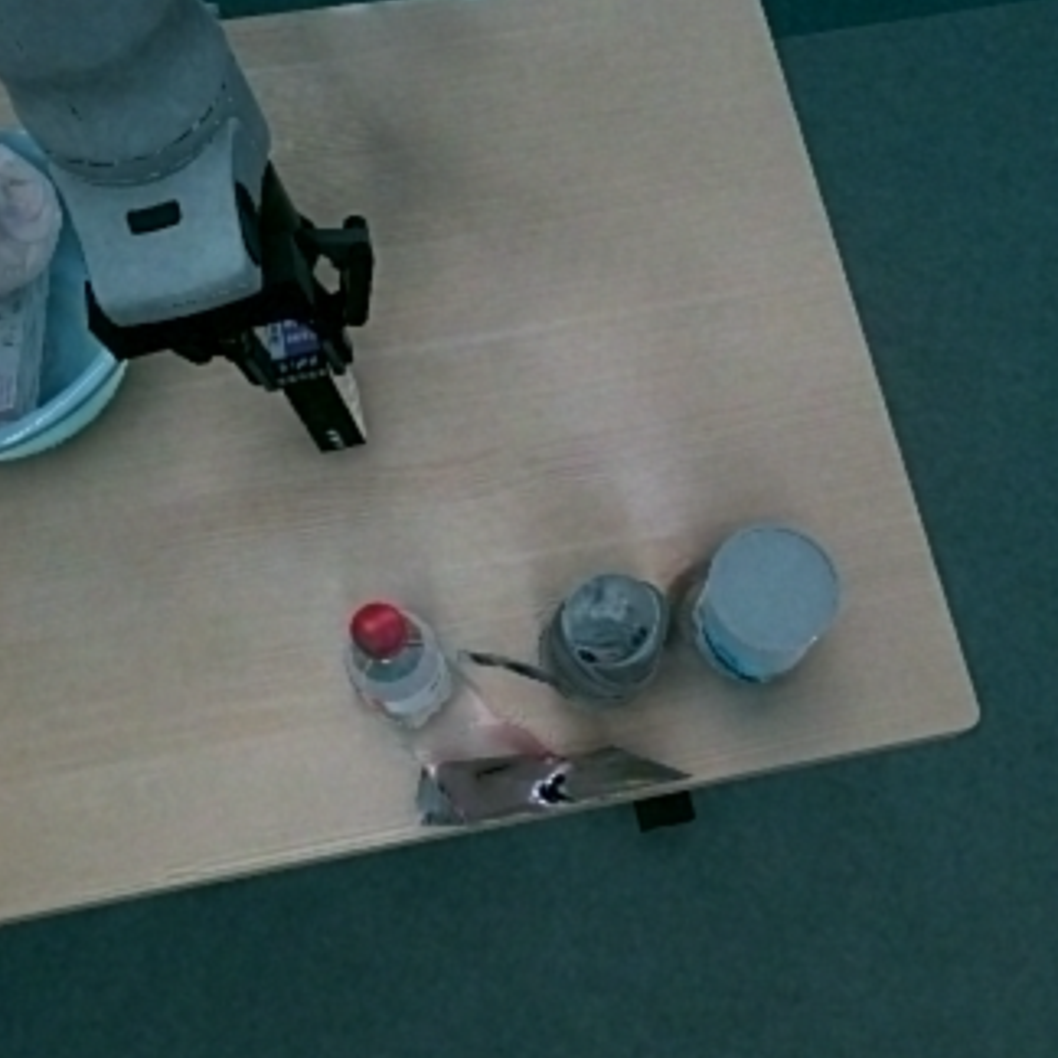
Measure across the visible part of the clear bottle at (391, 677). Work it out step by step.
True span ≈ 5.0 cm
Edges: (359, 695), (440, 652)
Apparent span = sqrt((440 - 359)^2 + (695 - 652)^2) = 92 px
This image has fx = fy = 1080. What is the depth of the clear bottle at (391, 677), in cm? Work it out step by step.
Distance from the camera = focal length * true span / apparent span = 1080 * 5.0 / 92 = 58.7 cm
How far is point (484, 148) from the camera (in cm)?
77.9
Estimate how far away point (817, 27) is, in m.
1.78
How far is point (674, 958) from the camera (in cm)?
132.5
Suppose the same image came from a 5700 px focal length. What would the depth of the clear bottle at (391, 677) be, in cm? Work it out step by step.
Distance from the camera = focal length * true span / apparent span = 5700 * 5.0 / 92 = 309.8 cm
